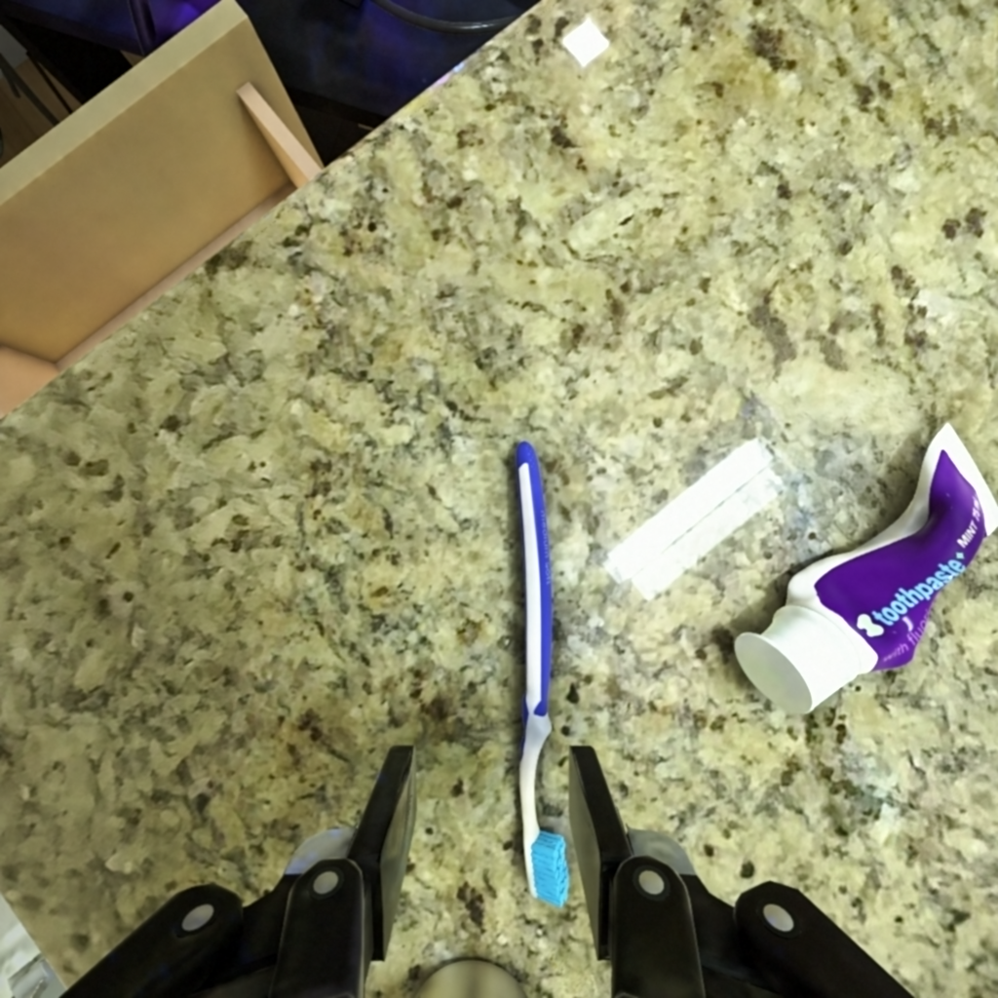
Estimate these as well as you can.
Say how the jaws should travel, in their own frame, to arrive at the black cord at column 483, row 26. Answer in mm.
left: 9 millimetres, up: 390 millimetres, forward: 195 millimetres
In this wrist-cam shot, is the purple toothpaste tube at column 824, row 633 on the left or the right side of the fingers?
right
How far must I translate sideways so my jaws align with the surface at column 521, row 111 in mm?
right: 12 millimetres
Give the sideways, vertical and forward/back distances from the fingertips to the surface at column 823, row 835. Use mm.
right: 135 millimetres, down: 65 millimetres, forward: 54 millimetres
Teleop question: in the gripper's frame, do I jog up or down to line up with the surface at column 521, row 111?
up
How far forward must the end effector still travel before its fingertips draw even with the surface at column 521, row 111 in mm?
88 millimetres
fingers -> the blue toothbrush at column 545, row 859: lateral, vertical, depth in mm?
right: 19 millimetres, down: 63 millimetres, forward: 41 millimetres
